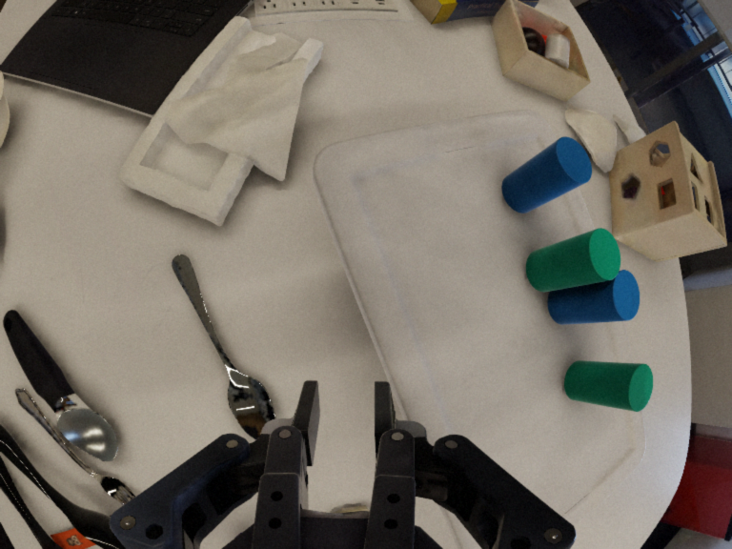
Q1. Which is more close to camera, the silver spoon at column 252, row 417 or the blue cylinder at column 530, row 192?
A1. the blue cylinder

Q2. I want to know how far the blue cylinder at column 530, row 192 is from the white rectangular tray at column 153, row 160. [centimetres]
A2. approx. 31.5 centimetres

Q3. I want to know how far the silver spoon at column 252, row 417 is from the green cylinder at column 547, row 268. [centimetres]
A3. approx. 25.3 centimetres

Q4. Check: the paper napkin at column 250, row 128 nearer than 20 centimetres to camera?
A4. nope

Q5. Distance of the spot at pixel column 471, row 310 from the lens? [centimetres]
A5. approx. 20.4 centimetres

